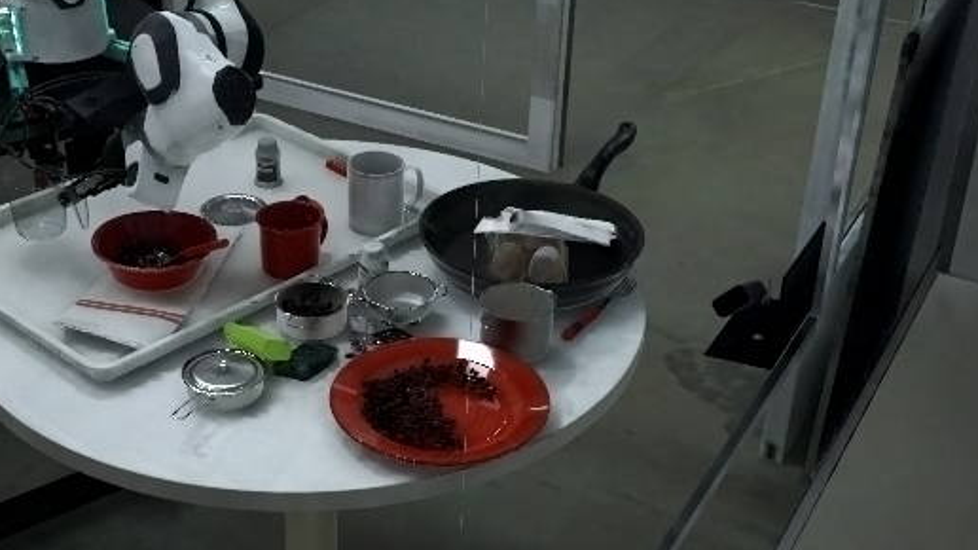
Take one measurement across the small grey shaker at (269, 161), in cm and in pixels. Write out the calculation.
True size ≈ 8.0 cm
Edge pixels: (269, 136), (269, 189)
Size in pixels = 189 - 136 = 53 px
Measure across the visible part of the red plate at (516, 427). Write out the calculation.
True size ≈ 25.9 cm
Edge pixels: (329, 402), (551, 402)
Size in pixels = 551 - 329 = 222 px
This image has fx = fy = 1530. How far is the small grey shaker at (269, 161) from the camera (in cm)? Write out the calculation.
Distance = focal length * true size / size in pixels = 1530 * 8.0 / 53 = 230.9 cm
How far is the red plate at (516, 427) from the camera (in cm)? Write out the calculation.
Distance = focal length * true size / size in pixels = 1530 * 25.9 / 222 = 178.5 cm
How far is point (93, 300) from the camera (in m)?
1.969
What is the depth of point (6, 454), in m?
2.890
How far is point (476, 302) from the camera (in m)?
2.026
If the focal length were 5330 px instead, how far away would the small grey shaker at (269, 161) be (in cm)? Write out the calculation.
Distance = focal length * true size / size in pixels = 5330 * 8.0 / 53 = 804.5 cm
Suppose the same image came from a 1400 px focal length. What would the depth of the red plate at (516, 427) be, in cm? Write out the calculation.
Distance = focal length * true size / size in pixels = 1400 * 25.9 / 222 = 163.3 cm
